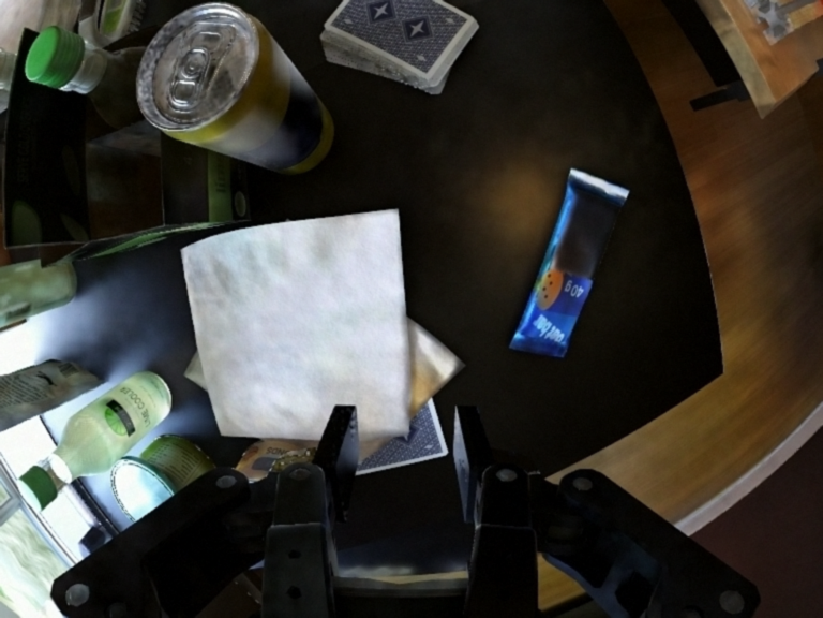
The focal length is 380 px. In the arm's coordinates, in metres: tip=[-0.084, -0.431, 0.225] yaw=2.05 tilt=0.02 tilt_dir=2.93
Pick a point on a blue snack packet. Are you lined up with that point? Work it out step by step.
Blue snack packet: at (553, 302)
Spot straight below the gripper: (406, 323)
Gap right in the picture ≈ 0.104 m
Gap up in the picture ≈ 0.018 m
Picture right, in the arm's axes = (cos(yaw), sin(yaw)) = (cos(2.05), sin(2.05)) = (-0.461, 0.887)
Picture up, in the arm's axes = (-sin(yaw), cos(yaw)) = (-0.887, -0.461)
Move = gap right * picture right + gap up * picture up = 0.104 * (-0.461, 0.887) + 0.018 * (-0.887, -0.461) = (-0.064, 0.084) m
New position = tip + move = (-0.084, -0.431) + (-0.064, 0.084) = (-0.148, -0.347) m
Length of the move = sqrt((-0.064)^2 + 0.084^2) = 0.106 m
Lined up (within 0.02 m)? 0.106 >= 0.02, so no
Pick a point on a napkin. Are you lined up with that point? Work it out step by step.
Napkin: at (428, 357)
Spot straight below the gripper: (406, 323)
Gap right in the picture ≈ 0.016 m
Gap up in the picture ≈ -0.026 m
Picture right, in the arm's axes = (cos(yaw), sin(yaw)) = (cos(2.05), sin(2.05)) = (-0.461, 0.887)
Picture up, in the arm's axes = (-sin(yaw), cos(yaw)) = (-0.887, -0.461)
Move = gap right * picture right + gap up * picture up = 0.016 * (-0.461, 0.887) + (-0.026) * (-0.887, -0.461) = (0.016, 0.026) m
New position = tip + move = (-0.084, -0.431) + (0.016, 0.026) = (-0.068, -0.405) m
Length of the move = sqrt(0.016^2 + 0.026^2) = 0.031 m
Lined up (within 0.02 m)? 0.031 >= 0.02, so no
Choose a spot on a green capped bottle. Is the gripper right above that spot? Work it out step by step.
Green capped bottle: at (130, 400)
Spot straight below the gripper: (406, 323)
Gap right in the picture ≈ -0.215 m
Gap up in the picture ≈ -0.049 m
Picture right, in the arm's axes = (cos(yaw), sin(yaw)) = (cos(2.05), sin(2.05)) = (-0.461, 0.887)
Picture up, in the arm's axes = (-sin(yaw), cos(yaw)) = (-0.887, -0.461)
Move = gap right * picture right + gap up * picture up = -0.215 * (-0.461, 0.887) + (-0.049) * (-0.887, -0.461) = (0.143, -0.168) m
New position = tip + move = (-0.084, -0.431) + (0.143, -0.168) = (0.059, -0.599) m
Length of the move = sqrt(0.143^2 + (-0.168)^2) = 0.221 m
Lined up (within 0.02 m)? 0.221 >= 0.02, so no
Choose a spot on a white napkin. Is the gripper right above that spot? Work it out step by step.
White napkin: at (280, 373)
Spot straight below the gripper: (406, 323)
Gap right in the picture ≈ -0.097 m
Gap up in the picture ≈ -0.039 m
Picture right, in the arm's axes = (cos(yaw), sin(yaw)) = (cos(2.05), sin(2.05)) = (-0.461, 0.887)
Picture up, in the arm's axes = (-sin(yaw), cos(yaw)) = (-0.887, -0.461)
Move = gap right * picture right + gap up * picture up = -0.097 * (-0.461, 0.887) + (-0.039) * (-0.887, -0.461) = (0.079, -0.068) m
New position = tip + move = (-0.084, -0.431) + (0.079, -0.068) = (-0.005, -0.499) m
Length of the move = sqrt(0.079^2 + (-0.068)^2) = 0.104 m
Lined up (within 0.02 m)? 0.104 >= 0.02, so no
